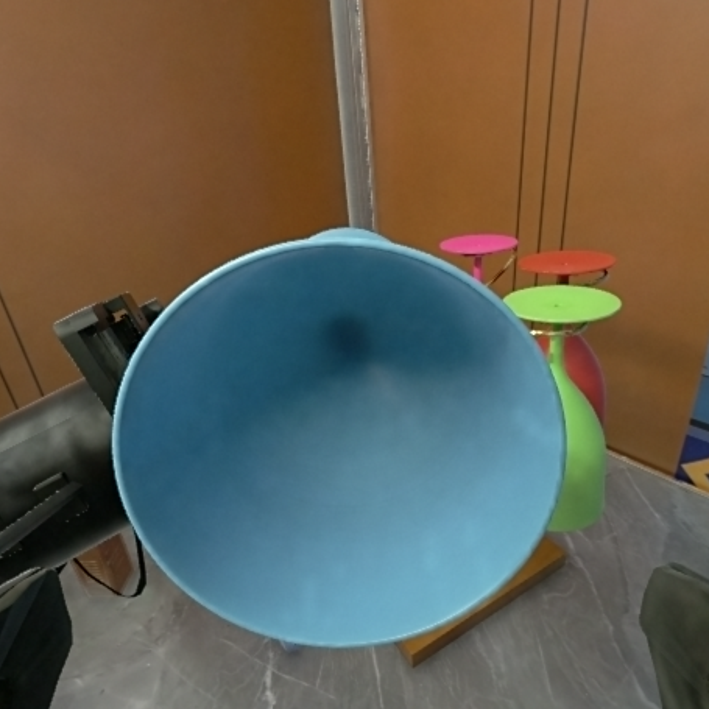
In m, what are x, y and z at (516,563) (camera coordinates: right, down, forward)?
(0.032, 0.041, 0.097)

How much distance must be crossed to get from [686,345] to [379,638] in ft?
2.204

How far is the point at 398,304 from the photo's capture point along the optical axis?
0.549 feet

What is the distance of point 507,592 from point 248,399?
1.511 feet

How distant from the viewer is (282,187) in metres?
0.873

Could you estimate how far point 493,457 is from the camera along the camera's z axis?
120 mm

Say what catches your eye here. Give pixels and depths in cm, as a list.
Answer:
- light blue wine glass (382, 471): 15.6 cm

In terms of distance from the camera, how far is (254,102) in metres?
0.798

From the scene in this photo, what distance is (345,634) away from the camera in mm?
103

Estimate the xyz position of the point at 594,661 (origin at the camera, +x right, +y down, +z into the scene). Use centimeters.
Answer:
(22.2, 28.6, 45.7)

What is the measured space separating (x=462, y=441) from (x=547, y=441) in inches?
1.86

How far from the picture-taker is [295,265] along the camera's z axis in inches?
5.67

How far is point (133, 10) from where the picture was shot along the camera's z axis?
26.10 inches

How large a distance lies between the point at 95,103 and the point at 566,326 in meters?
0.658

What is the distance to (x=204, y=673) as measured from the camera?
0.476 meters
